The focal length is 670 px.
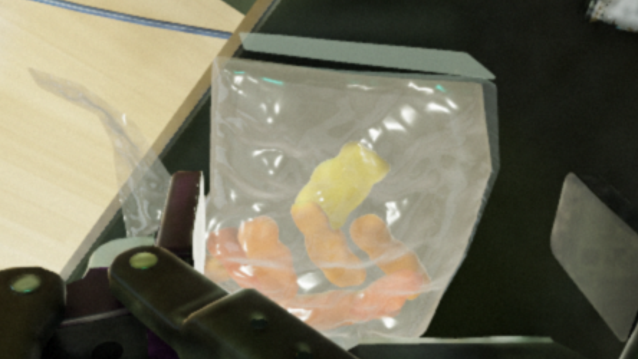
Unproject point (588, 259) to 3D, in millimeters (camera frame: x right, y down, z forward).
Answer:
(59, 18, 153)

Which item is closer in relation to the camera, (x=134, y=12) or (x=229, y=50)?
(x=229, y=50)

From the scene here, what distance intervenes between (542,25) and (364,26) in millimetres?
44

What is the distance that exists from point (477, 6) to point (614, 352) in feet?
0.52

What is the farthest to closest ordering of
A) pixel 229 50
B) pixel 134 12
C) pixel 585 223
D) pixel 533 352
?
pixel 134 12, pixel 229 50, pixel 585 223, pixel 533 352

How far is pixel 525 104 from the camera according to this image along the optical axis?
18.7 cm

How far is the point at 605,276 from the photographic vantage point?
0.15 metres

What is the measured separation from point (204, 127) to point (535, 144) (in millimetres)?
93

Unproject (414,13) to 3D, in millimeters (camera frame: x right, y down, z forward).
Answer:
(23, -40, 168)

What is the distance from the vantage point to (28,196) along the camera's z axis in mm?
1083

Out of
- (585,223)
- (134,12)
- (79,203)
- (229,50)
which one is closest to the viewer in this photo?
(585,223)

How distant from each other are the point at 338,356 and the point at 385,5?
103 millimetres

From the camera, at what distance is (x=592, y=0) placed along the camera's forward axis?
168 mm

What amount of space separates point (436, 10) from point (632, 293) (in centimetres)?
7.8

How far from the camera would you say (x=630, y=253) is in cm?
13.8

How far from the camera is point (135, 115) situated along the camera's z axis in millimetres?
1012

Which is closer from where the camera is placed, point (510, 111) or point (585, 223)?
point (585, 223)

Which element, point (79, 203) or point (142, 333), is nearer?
point (142, 333)

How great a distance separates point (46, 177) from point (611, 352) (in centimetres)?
97.9

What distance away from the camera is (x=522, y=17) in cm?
17.1

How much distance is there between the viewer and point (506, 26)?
0.566 feet

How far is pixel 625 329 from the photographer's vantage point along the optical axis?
0.14 metres

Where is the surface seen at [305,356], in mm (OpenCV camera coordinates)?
(-2, 23, 86)
